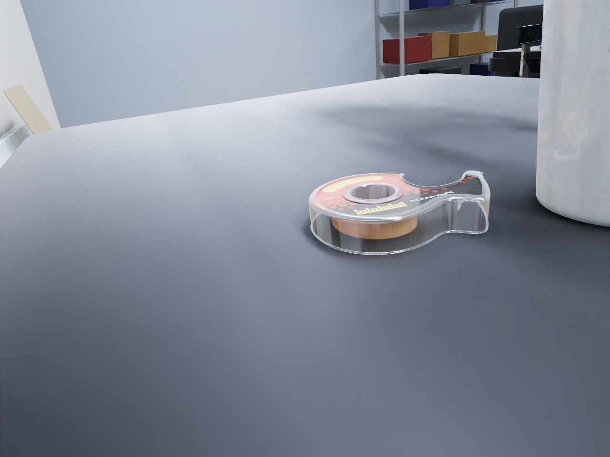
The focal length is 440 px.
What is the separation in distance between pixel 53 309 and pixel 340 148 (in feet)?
0.843

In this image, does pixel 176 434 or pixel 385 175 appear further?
pixel 385 175

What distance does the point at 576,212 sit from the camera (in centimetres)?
20.0

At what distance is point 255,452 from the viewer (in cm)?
10.6

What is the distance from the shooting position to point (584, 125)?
18.3 cm

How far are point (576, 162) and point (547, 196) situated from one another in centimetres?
2.5

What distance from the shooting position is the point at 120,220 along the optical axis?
262mm

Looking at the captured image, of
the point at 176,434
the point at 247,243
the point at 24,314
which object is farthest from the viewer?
the point at 247,243

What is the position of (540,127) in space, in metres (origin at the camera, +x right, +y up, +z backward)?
(0.114, 0.049, -0.211)

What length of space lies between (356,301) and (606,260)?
3.91 inches

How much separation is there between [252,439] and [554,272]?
12.7cm

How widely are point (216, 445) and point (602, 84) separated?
18.9 cm

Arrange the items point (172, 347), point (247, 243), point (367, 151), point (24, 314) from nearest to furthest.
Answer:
point (172, 347)
point (24, 314)
point (247, 243)
point (367, 151)

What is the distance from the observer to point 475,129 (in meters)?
0.389

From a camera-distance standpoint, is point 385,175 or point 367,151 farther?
point 367,151

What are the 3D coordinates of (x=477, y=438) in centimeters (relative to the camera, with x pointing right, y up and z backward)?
(4.1, -5.0, -10.4)

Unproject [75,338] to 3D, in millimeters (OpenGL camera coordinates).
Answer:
(-82, -39, -156)

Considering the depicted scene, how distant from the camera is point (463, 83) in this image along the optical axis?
666 millimetres

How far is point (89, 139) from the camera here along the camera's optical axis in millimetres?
529

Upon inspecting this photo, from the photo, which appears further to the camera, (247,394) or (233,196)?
(233,196)

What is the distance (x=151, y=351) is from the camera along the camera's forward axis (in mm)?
145

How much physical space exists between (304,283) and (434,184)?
130mm

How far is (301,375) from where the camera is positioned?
5.05 inches
